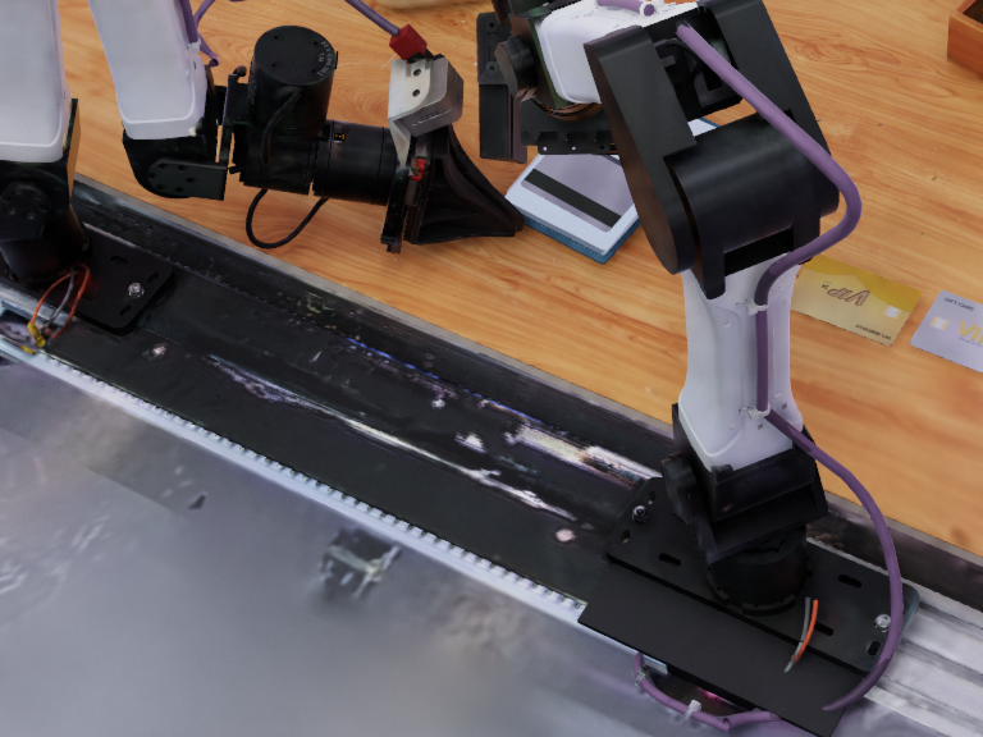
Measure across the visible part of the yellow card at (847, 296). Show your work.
Actual size ≈ 8.5 cm
Edges: (797, 278), (907, 319)
Apparent size = √((907 - 797)² + (319 - 278)²) = 117 px
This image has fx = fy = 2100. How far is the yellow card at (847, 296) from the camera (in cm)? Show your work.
Depth = focal length · actual size / apparent size = 2100 · 8.5 / 117 = 152.6 cm
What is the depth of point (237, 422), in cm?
150.0
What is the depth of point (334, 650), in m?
1.38
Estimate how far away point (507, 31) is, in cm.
146.8
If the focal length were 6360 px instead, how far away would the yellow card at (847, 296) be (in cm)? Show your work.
Depth = focal length · actual size / apparent size = 6360 · 8.5 / 117 = 462.1 cm
